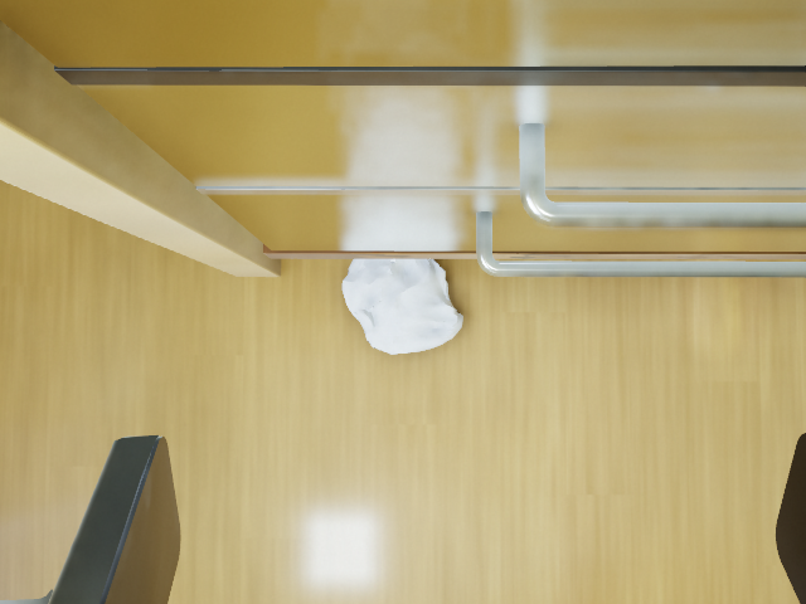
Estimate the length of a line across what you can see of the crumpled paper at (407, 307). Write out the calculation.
Real size: about 10.2 cm
Edge pixels: (349, 307), (454, 307)
Size in pixels = 454 - 349 = 105 px
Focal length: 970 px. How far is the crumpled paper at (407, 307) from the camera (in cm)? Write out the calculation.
Distance = focal length * real size / size in pixels = 970 * 10.2 / 105 = 94.2 cm
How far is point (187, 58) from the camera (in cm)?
29.4
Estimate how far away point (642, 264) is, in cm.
59.4
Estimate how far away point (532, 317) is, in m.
0.966
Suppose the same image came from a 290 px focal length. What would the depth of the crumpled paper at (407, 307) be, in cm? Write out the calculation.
Distance = focal length * real size / size in pixels = 290 * 10.2 / 105 = 28.2 cm
